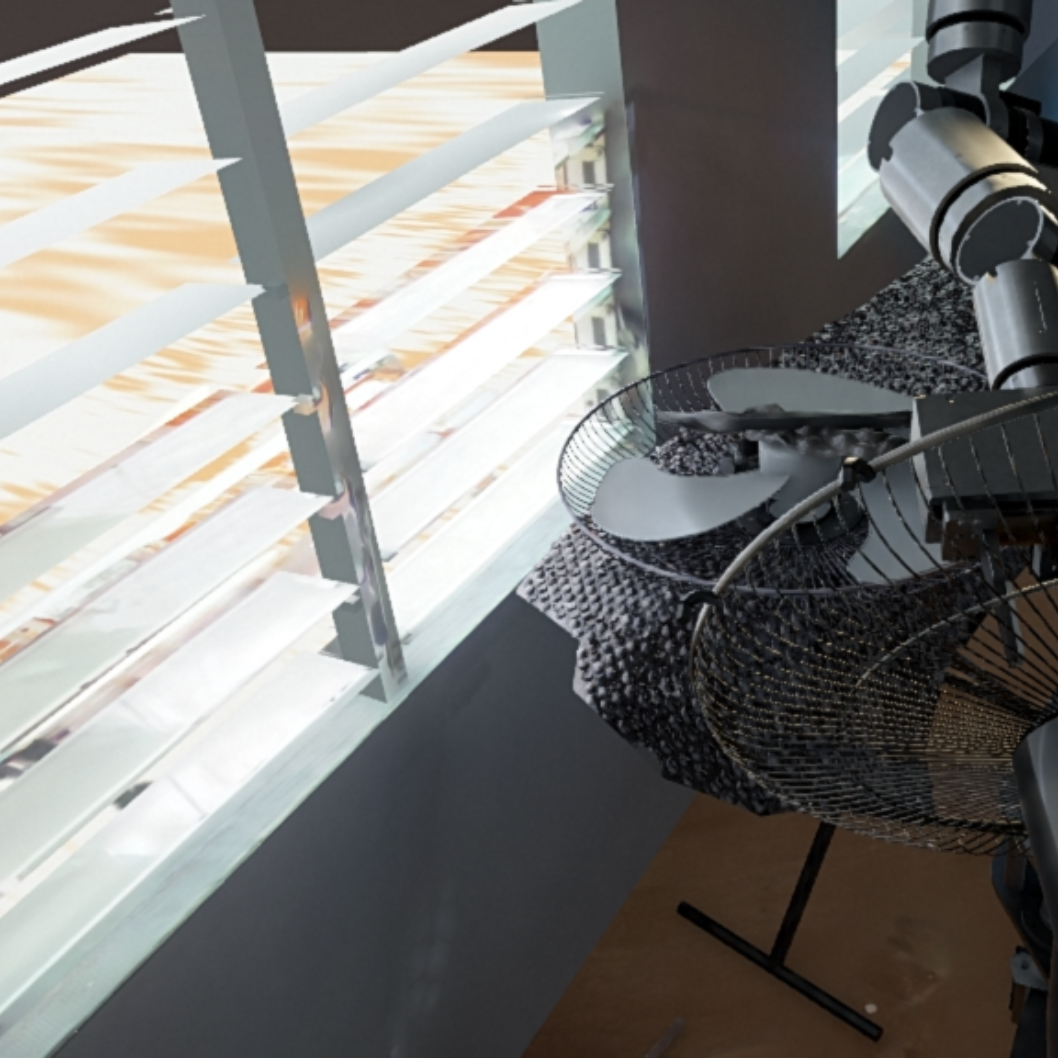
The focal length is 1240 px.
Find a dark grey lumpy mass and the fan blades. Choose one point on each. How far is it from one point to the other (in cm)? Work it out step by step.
Dark grey lumpy mass: pixel (805, 439), depth ≈ 105.0 cm
Fan blades: pixel (785, 472), depth ≈ 106.0 cm
Gap across the image ≈ 3.1 cm
Depth gap = 106.0 - 105.0 = 1.0 cm
Straight-line distance = √(gap across the image² + depth gap²) = √(3.1² + 1.0²) = 3.3 cm
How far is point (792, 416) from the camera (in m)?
1.067
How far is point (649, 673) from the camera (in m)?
1.006
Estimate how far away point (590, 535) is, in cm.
101.0
